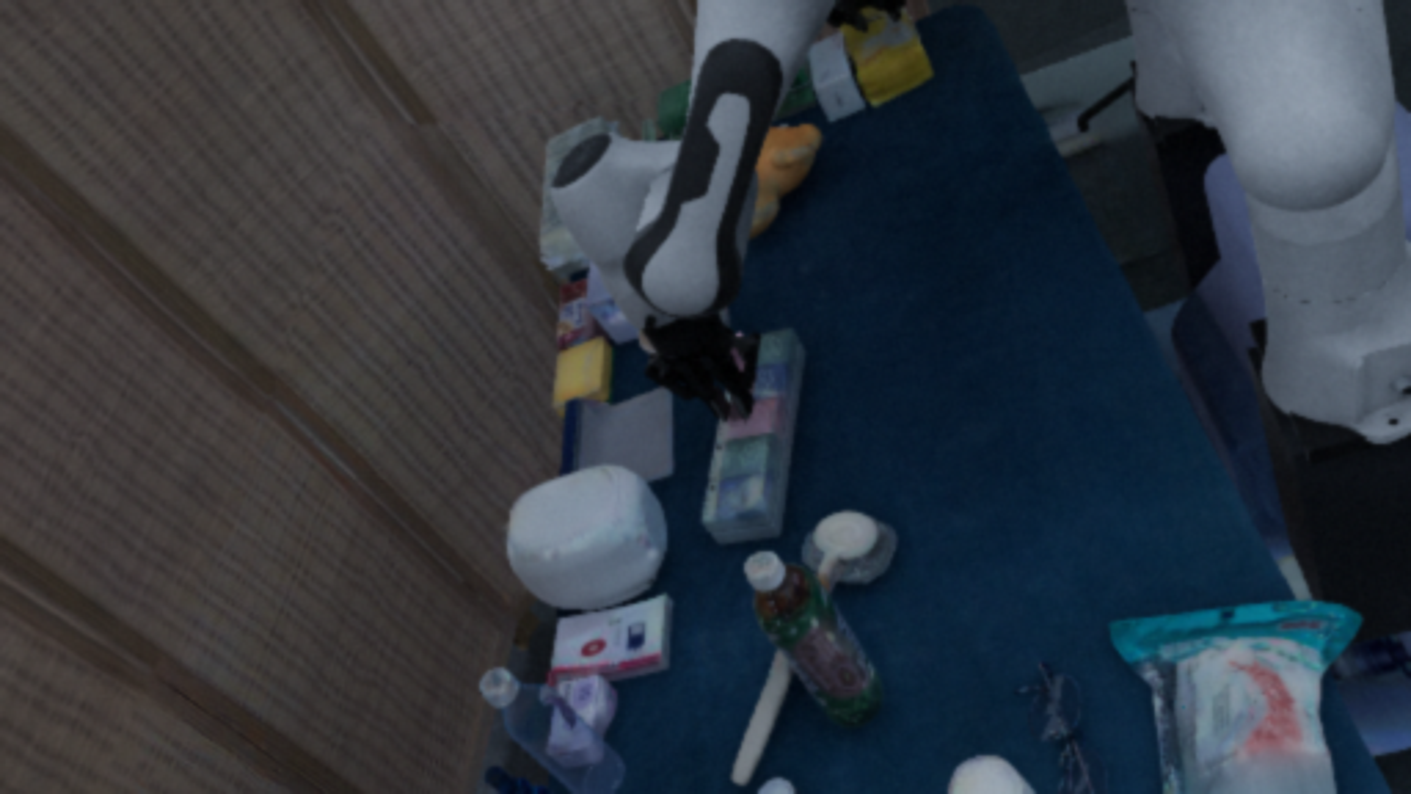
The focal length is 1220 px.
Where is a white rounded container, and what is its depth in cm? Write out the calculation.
Location: (588, 544)
Endpoints: (517, 575), (659, 504)
Apparent size = √((659 − 517)² + (575 − 504)²) = 159 px
Real size ≈ 16.7 cm
Distance = focal length × real size / apparent size = 1220 × 16.7 / 159 = 128.1 cm
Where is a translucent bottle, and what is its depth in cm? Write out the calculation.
Location: (549, 737)
Endpoints: (539, 760), (581, 718)
Apparent size = √((581 − 539)² + (760 − 718)²) = 59 px
Real size ≈ 5.2 cm
Distance = focal length × real size / apparent size = 1220 × 5.2 / 59 = 107.5 cm
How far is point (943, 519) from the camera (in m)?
1.208
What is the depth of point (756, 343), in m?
1.213
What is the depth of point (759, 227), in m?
1.636
